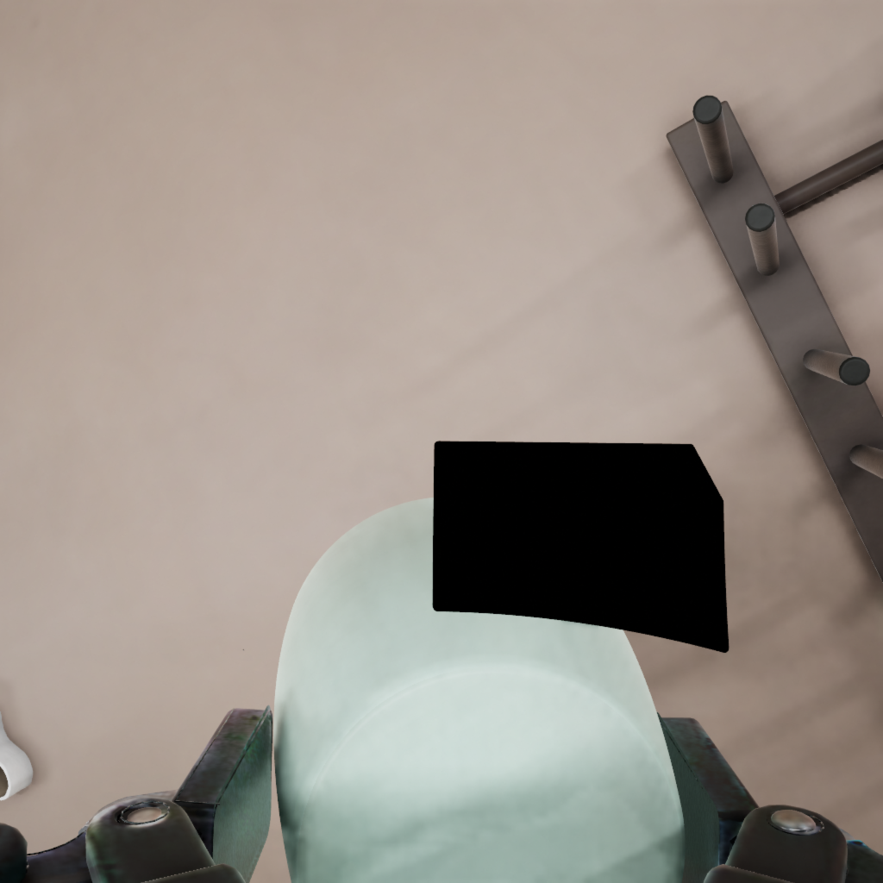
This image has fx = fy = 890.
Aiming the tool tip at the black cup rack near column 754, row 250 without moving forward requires 3.8 inches to the right and 4.4 inches up.
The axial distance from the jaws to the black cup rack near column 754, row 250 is 5.1 inches.
